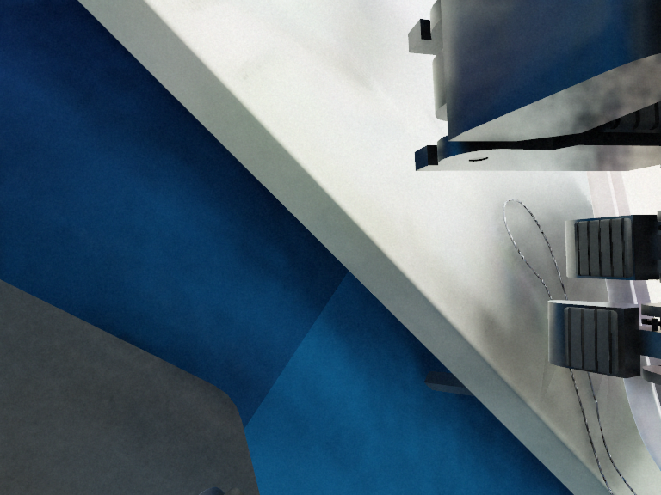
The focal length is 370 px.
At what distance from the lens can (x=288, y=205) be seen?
0.616ft

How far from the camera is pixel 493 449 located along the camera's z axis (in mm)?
1206

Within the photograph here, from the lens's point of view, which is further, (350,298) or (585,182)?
(350,298)

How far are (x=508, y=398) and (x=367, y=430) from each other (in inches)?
33.70

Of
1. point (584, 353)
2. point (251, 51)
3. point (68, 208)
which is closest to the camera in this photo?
point (584, 353)

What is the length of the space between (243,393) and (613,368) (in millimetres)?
813

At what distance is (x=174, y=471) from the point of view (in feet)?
1.253

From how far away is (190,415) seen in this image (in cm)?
40.0

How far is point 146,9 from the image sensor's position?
0.140m

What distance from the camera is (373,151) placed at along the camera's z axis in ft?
0.600

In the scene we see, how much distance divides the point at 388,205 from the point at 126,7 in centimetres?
13.5

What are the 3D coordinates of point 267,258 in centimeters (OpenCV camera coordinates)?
(-15.7, 2.7, 92.4)

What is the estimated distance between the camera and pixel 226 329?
0.836 metres

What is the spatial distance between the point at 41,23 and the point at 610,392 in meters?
1.092

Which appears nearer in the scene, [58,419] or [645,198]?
[645,198]

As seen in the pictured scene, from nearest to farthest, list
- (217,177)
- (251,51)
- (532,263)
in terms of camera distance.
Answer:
(251,51)
(532,263)
(217,177)

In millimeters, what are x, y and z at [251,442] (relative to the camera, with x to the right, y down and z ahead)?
(-172, 426, 815)

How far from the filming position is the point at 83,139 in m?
0.763

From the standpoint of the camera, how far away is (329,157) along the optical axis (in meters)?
0.167

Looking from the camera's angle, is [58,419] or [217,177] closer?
[58,419]

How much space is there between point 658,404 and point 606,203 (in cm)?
7.9

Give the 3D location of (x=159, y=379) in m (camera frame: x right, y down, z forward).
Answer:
(-0.180, 0.139, 0.392)

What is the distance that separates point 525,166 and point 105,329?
81.7cm
